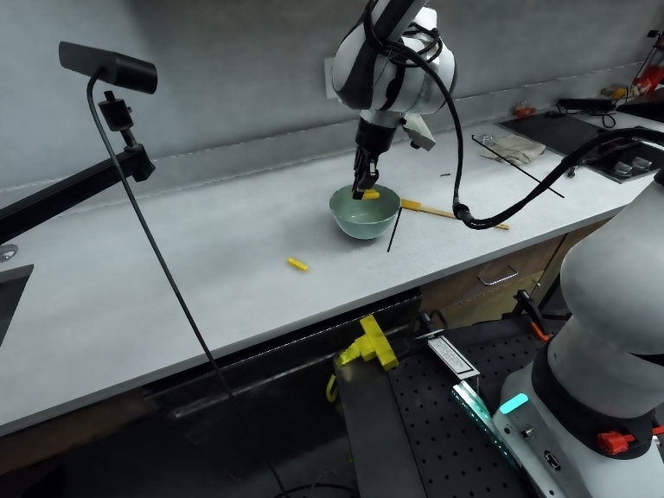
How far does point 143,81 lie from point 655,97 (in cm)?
178.2

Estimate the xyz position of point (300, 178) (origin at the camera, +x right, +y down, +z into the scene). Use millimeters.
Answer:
(-99, -222, 1005)

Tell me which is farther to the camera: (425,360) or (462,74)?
(462,74)

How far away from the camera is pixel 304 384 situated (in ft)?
2.577

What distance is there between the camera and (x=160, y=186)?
3.179ft

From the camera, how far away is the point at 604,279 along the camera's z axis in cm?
23.2

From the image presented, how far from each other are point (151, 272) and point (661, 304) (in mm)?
812

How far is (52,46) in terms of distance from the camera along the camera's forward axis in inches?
27.89

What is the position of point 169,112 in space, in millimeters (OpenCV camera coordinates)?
(-446, -372, 872)

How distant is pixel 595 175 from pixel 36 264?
1517 millimetres

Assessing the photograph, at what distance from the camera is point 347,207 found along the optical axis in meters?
0.813

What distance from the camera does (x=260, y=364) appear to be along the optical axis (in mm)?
652

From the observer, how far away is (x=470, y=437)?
1.652ft

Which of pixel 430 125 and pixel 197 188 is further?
pixel 430 125

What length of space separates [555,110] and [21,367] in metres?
1.840

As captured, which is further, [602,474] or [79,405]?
[79,405]

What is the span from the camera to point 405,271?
69.6 centimetres
